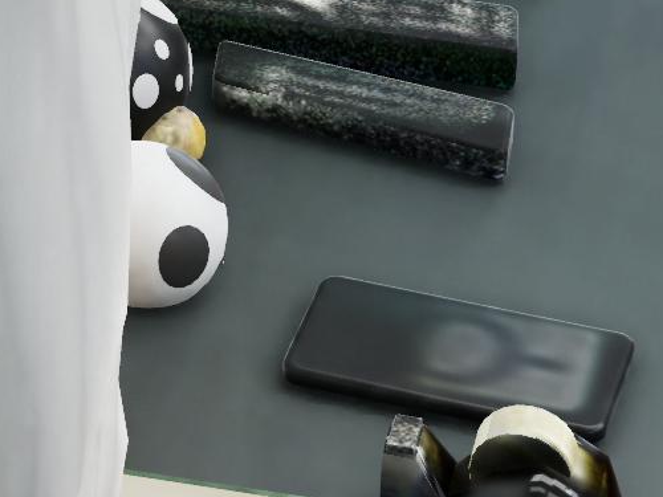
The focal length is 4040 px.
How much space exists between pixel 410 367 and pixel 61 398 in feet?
3.110

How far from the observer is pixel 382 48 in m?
2.071

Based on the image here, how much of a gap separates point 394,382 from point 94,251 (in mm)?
945

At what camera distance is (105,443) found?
39.83 inches

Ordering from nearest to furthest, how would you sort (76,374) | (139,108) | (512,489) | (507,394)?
(76,374), (512,489), (507,394), (139,108)

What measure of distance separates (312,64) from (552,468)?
383mm

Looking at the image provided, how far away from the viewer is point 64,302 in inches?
35.54

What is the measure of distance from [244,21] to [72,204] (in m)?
1.188

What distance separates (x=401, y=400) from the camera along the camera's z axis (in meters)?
1.845

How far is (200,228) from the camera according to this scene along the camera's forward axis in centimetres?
188.1

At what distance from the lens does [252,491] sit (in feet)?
4.124

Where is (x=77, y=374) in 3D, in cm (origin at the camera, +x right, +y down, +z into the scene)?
(-5.8, 2.9, 91.8)

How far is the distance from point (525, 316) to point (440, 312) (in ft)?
0.131

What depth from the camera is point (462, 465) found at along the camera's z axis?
176.5cm

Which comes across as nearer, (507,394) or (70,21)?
(70,21)

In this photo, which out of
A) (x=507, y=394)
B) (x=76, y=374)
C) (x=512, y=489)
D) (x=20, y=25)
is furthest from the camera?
(x=507, y=394)

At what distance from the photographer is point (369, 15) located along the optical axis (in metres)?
2.080

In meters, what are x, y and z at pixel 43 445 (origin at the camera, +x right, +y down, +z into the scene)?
(-0.065, 0.045, 0.918)

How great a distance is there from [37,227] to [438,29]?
119.7 centimetres

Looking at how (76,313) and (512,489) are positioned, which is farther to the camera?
(512,489)

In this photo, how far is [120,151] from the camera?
91.4 centimetres

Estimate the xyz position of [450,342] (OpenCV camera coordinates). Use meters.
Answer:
(0.055, 0.044, 1.875)

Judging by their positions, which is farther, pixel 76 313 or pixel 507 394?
pixel 507 394
